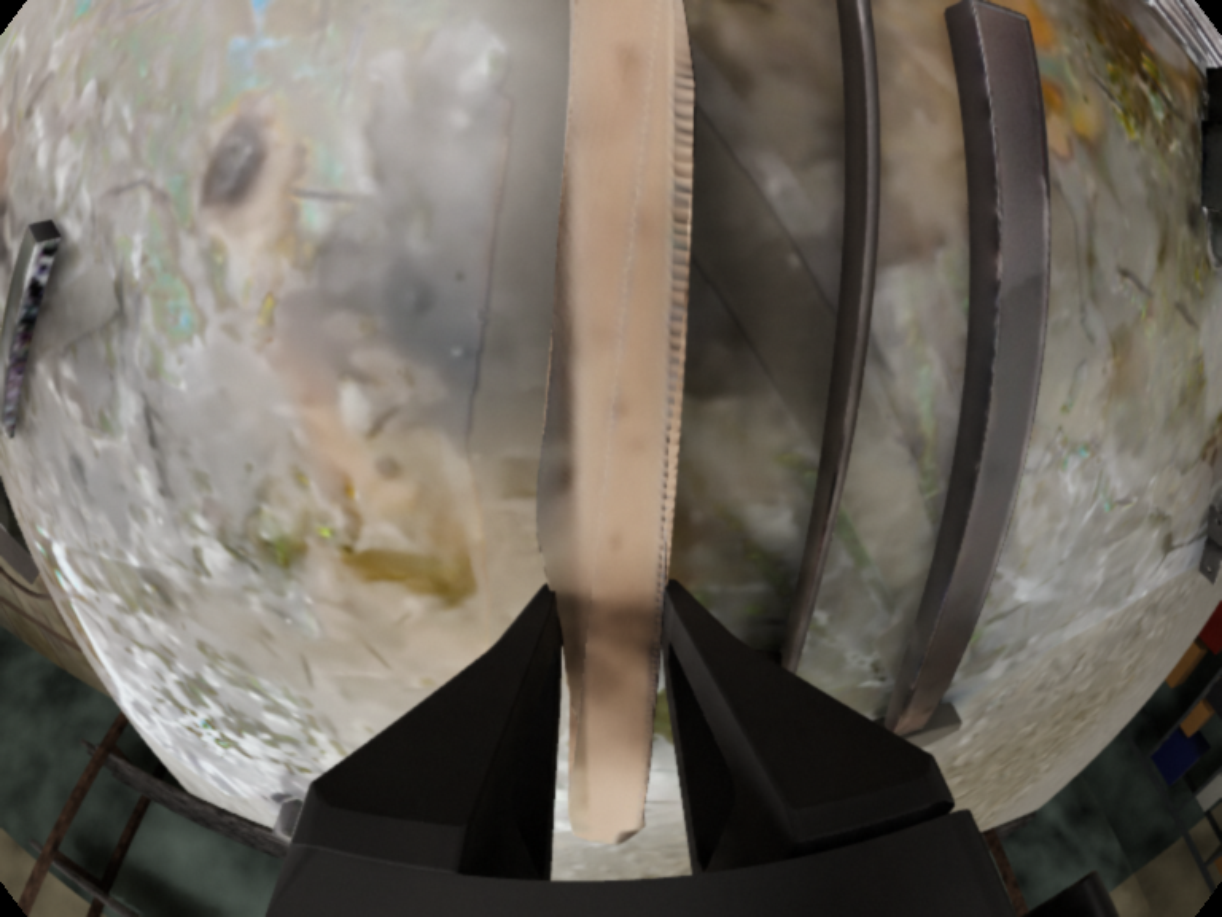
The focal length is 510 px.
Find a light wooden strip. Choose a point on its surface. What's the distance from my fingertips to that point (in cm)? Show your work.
Where the fingertips would meet: pixel (610, 602), depth ≈ 11.5 cm
Light wooden strip: pixel (626, 530), depth ≈ 9.9 cm
Ahead = object depth - fingertip depth = 9.9 - 11.5 = -1.6 cm
Right of the fingertips ≈ 0.3 cm
Down from the fingertips ≈ -1.9 cm
Straight-line distance = sqrt(ahead^2 + right^2 + down^2) = sqrt((-1.6)^2 + 0.3^2 + (-1.9)^2) = 2.5 cm
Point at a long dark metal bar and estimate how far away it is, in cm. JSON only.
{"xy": [855, 45], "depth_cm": 8.9}
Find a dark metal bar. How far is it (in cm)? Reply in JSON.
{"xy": [1019, 339], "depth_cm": 12.7}
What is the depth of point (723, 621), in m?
0.20
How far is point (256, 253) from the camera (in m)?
0.13
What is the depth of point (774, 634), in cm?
20.2
